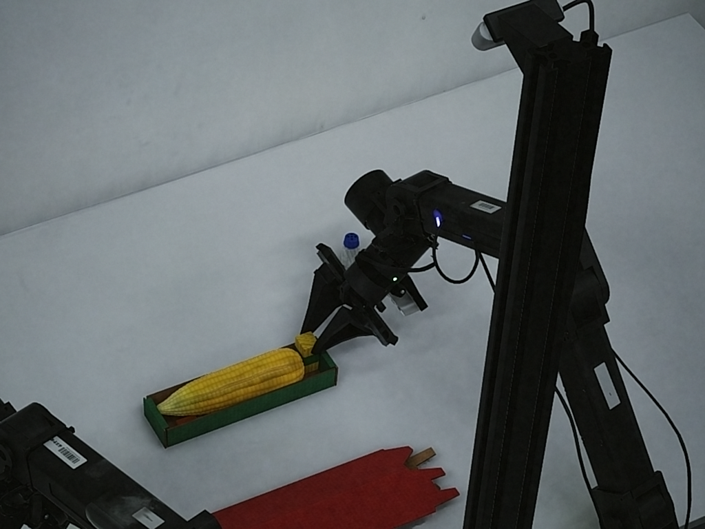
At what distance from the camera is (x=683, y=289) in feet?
9.527

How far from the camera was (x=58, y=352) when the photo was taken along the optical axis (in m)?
2.775

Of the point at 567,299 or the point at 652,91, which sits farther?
the point at 652,91

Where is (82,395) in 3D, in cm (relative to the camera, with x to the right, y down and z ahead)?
(-32.5, 15.7, 272.8)

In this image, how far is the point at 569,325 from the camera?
8.046ft

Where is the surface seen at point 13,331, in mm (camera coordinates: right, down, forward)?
(-417, 83, 2796)

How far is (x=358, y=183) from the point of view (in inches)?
106.70

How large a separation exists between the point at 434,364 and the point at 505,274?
0.917 metres

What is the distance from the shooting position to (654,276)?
2918 mm

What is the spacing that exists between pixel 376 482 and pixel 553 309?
73.1 centimetres

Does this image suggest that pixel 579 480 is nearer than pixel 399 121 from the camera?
Yes

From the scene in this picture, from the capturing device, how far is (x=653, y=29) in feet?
10.733

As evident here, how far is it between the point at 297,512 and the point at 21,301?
0.492 meters

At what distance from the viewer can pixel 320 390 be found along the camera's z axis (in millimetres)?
2749

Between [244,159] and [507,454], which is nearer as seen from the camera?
[507,454]

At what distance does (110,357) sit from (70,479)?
65.6 centimetres

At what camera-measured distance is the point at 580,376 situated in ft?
8.121
